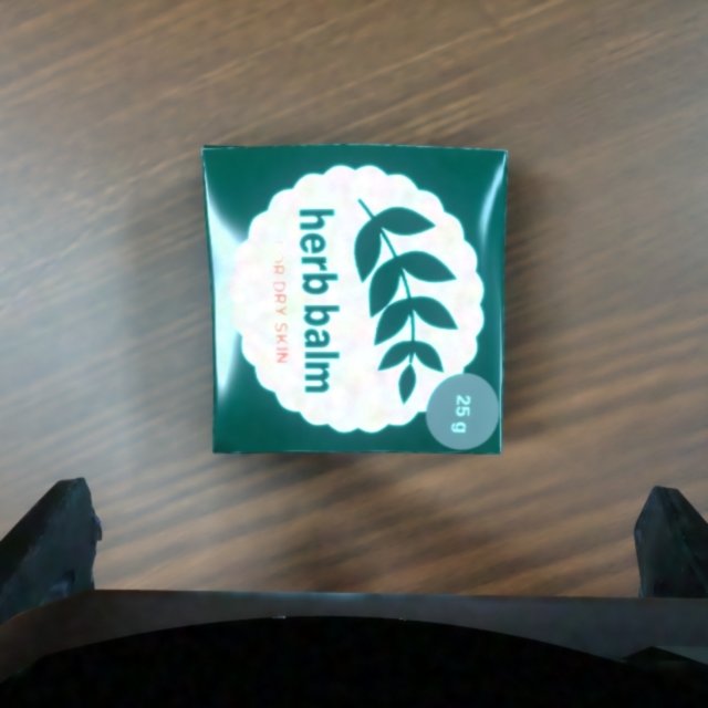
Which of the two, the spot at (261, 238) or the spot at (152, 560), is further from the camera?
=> spot at (152, 560)
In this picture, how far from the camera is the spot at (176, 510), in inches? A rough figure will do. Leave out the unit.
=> 7
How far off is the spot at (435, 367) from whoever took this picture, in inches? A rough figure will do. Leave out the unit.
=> 6
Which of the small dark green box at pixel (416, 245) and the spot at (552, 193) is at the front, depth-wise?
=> small dark green box at pixel (416, 245)
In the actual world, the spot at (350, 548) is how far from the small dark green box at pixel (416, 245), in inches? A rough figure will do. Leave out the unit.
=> 3
